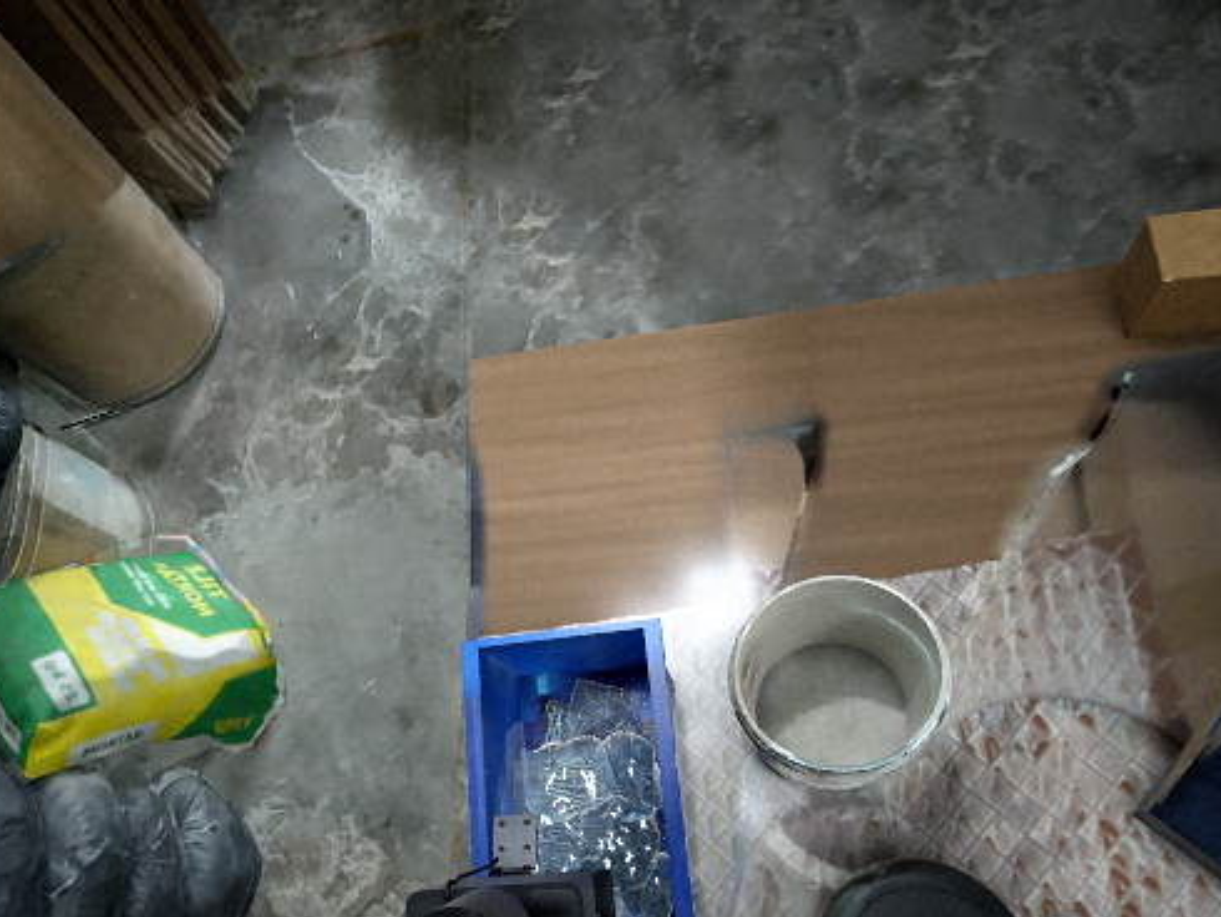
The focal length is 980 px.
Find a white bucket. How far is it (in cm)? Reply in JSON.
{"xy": [848, 644], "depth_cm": 82.2}
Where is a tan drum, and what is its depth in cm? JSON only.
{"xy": [83, 302], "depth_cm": 201.6}
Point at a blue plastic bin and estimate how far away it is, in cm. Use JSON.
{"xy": [529, 661], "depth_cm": 82.6}
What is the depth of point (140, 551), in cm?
215.2
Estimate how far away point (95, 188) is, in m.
1.940
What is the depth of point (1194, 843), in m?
0.696
